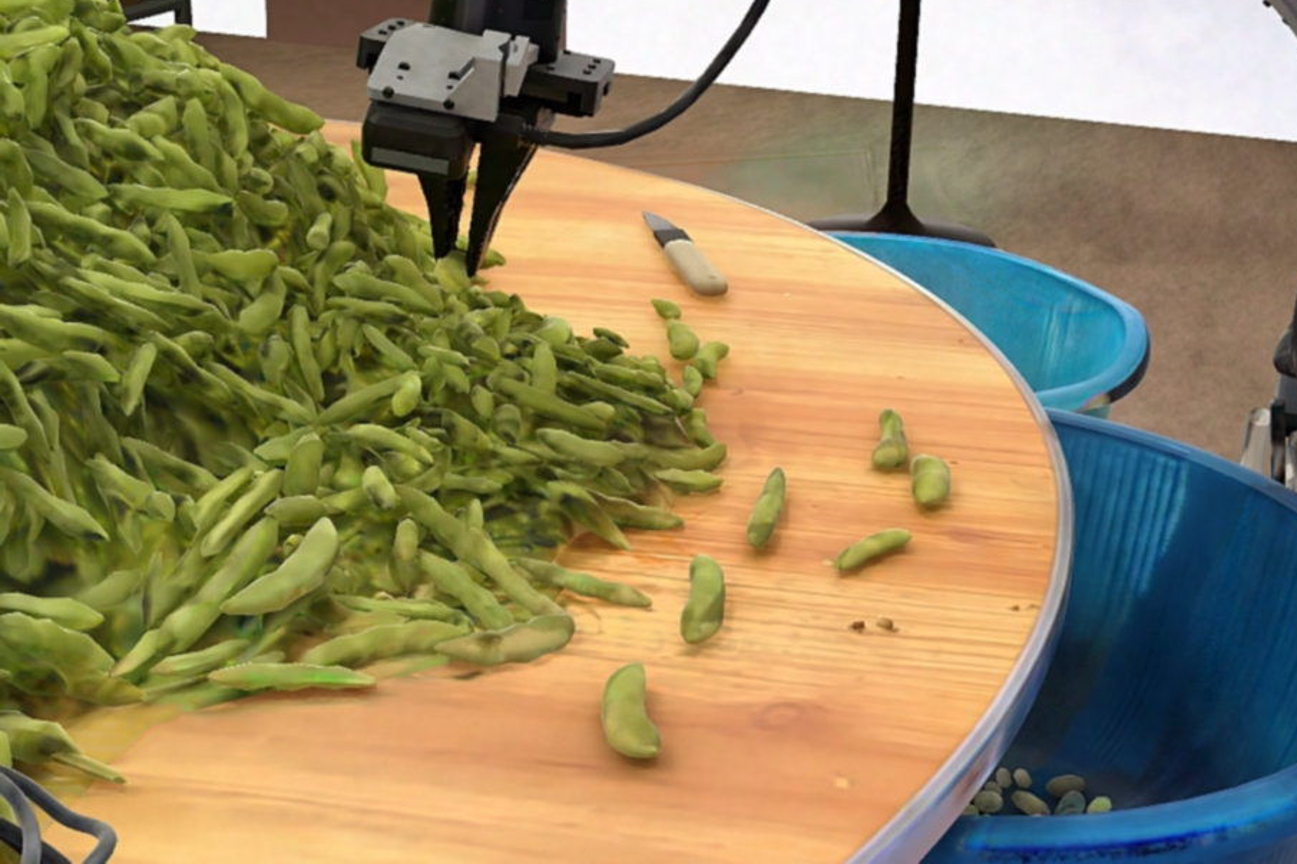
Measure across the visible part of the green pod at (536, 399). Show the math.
Physical span ≈ 4.6 cm
Opposite edges: (498, 382), (604, 430)
Span in pixels = √((604 − 498)² + (430 − 382)²) = 116 px
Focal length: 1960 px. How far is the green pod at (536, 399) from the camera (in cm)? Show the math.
Distance = focal length × physical span / span in pixels = 1960 × 4.6 / 116 = 77.7 cm
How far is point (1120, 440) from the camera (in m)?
0.99
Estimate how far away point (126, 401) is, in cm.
68.6
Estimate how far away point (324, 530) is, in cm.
68.0
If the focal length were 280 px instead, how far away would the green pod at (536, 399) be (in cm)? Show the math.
Distance = focal length × physical span / span in pixels = 280 × 4.6 / 116 = 11.1 cm
